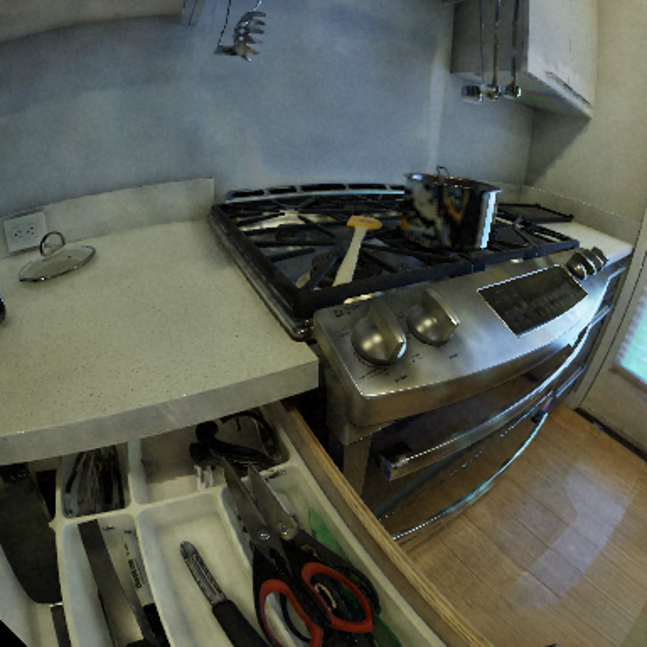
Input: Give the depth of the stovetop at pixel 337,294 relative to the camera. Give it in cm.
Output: From the lens, the stovetop at pixel 337,294 is about 35.2 centimeters away.
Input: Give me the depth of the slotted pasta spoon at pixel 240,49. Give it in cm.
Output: The camera is separated from the slotted pasta spoon at pixel 240,49 by 38.1 centimeters.
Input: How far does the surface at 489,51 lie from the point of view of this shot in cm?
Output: The distance between the lens and the surface at 489,51 is 70.0 centimeters.
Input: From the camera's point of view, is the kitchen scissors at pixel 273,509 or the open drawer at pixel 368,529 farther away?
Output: Between the kitchen scissors at pixel 273,509 and the open drawer at pixel 368,529, the one that lies farther from the camera is the kitchen scissors.
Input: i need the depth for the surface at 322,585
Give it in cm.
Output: From the viewpoint of this photo, the surface at 322,585 is 23.2 centimeters away.
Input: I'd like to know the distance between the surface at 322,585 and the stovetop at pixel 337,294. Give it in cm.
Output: The distance from the surface at 322,585 to the stovetop at pixel 337,294 is 29.1 centimeters.
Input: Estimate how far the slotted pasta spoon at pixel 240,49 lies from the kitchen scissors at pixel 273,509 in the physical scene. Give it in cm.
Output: The real-world distance between the kitchen scissors at pixel 273,509 and the slotted pasta spoon at pixel 240,49 is approximately 61.3 centimeters.
